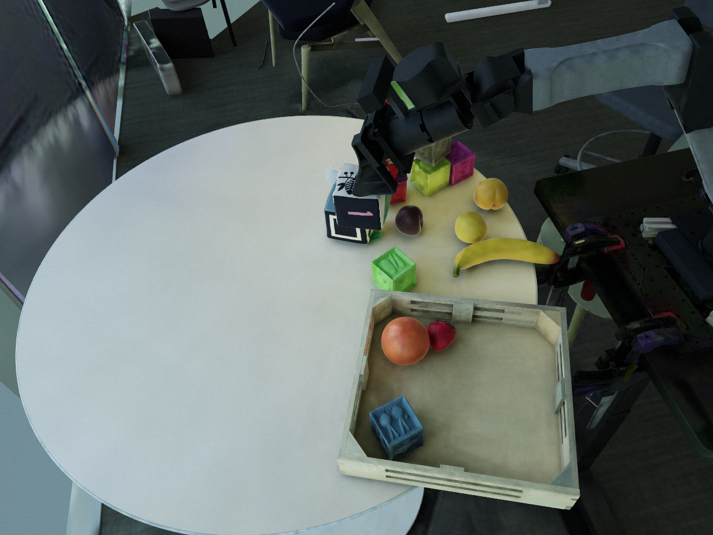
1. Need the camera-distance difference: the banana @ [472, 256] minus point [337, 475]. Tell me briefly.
The front-to-back separation from point [337, 475] back to the banana @ [472, 256] is 19.3 cm.
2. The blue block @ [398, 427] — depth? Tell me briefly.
Along the camera's viewing axis, the blue block @ [398, 427] is 75.5 cm out.
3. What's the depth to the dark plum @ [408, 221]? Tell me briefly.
In this image, the depth of the dark plum @ [408, 221] is roughly 101.5 cm.
